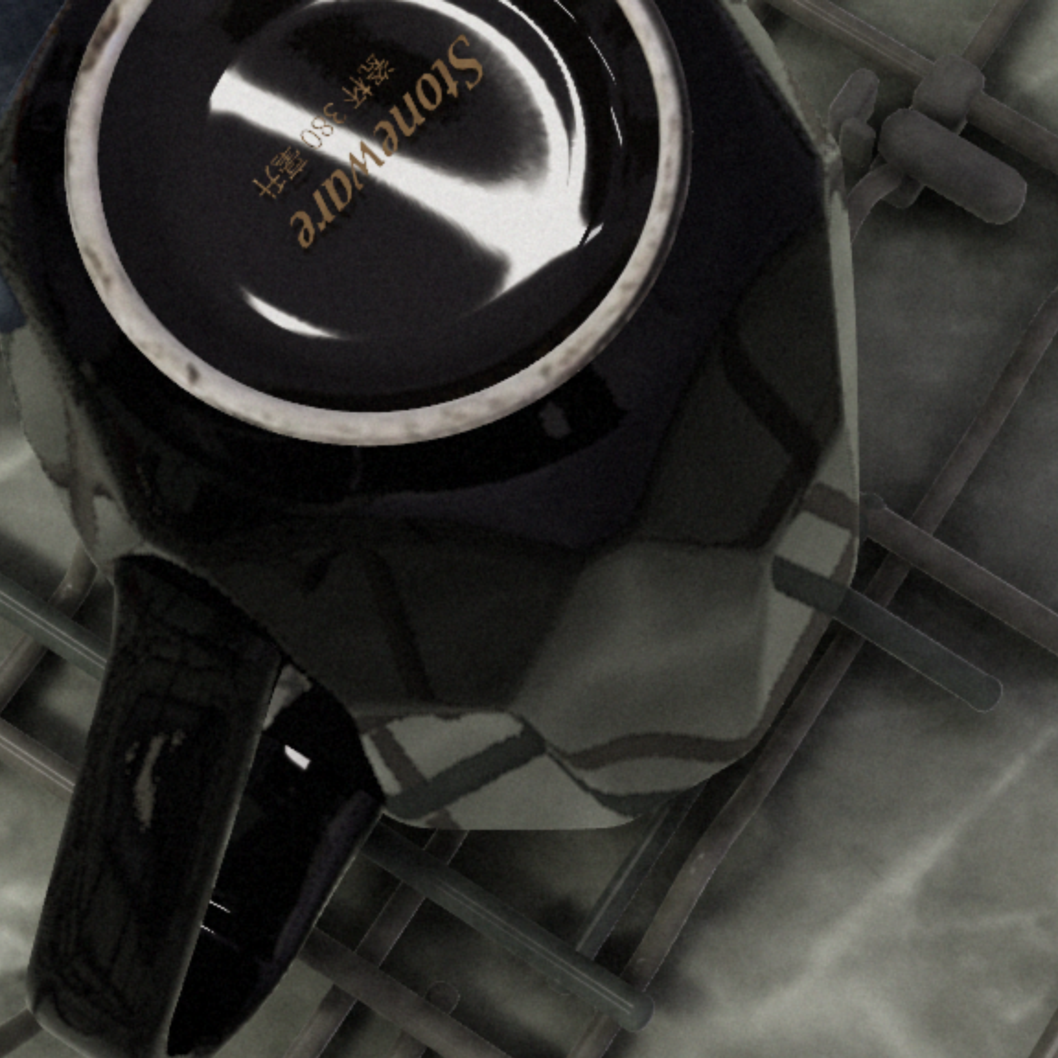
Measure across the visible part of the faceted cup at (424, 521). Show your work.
Real size ~ 7.2 cm
Edges: (83, 546), (859, 490)
Size in pixels = sqrt((859 - 83)**2 + (546 - 490)**2) = 778 px
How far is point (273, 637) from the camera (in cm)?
17.8
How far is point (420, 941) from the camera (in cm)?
27.3
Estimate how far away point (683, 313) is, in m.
0.164
